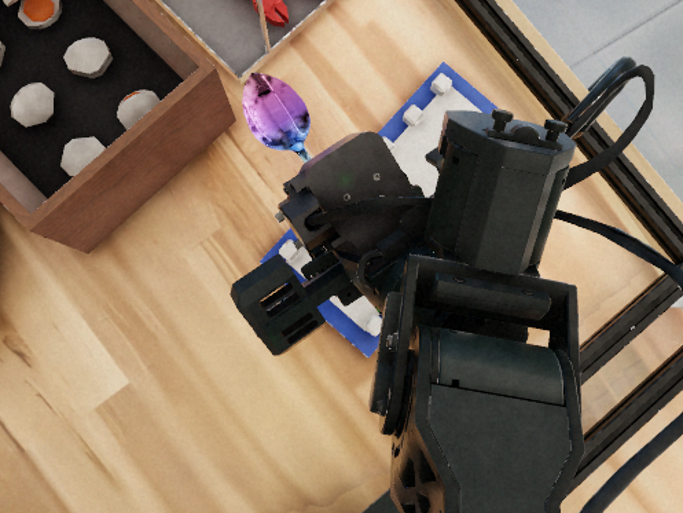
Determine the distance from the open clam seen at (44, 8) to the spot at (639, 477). Roughly 0.612 m.
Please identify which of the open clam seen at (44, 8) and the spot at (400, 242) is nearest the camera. The nearer one is the spot at (400, 242).
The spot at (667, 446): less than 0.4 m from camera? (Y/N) Y
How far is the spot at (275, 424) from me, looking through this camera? It's 0.515 m away.
